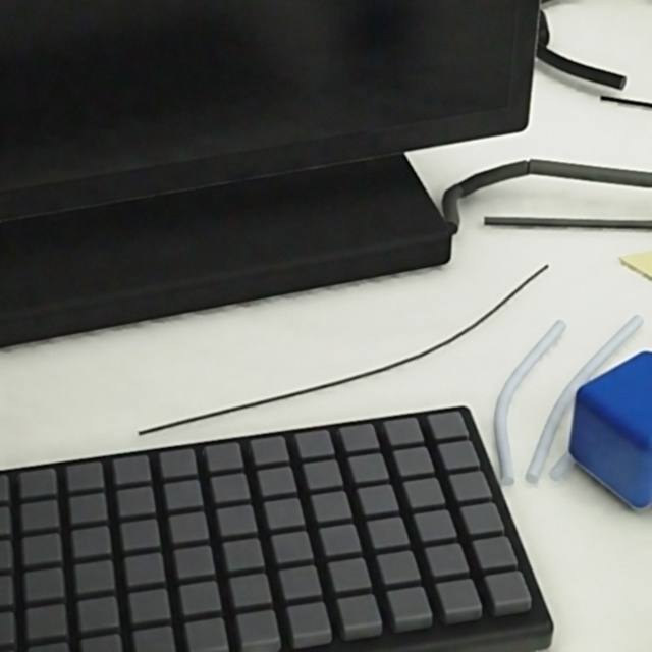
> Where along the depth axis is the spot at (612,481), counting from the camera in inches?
Approx. 24.3 inches
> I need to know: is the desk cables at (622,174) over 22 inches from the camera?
Yes
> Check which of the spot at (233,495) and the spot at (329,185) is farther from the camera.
The spot at (329,185)
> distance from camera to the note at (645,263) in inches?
Approx. 29.3 inches
